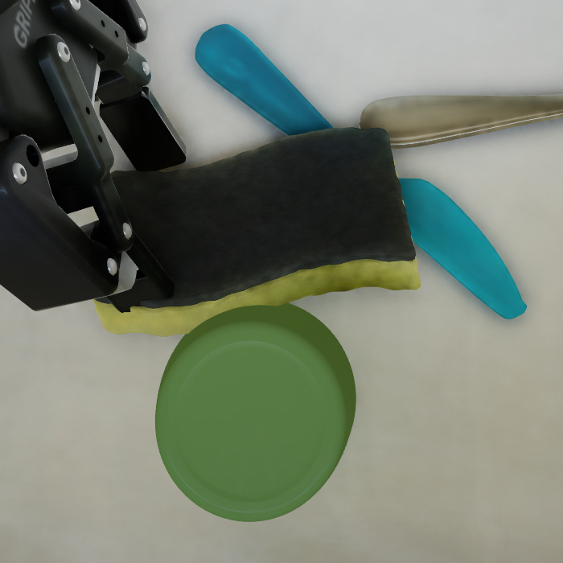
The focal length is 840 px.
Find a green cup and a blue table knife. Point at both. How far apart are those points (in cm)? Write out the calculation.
Green cup: pixel (271, 388), depth ≈ 25.1 cm
Blue table knife: pixel (461, 235), depth ≈ 33.5 cm
Difference across the image ≈ 9.3 cm
Depth difference = 33.5 − 25.1 = 8.4 cm
Straight-line distance = √(difference across the image² + depth difference²) = √(9.3² + 8.4²) = 12.5 cm
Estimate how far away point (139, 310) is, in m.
0.293
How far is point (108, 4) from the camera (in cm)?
31.8
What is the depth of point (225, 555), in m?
0.331
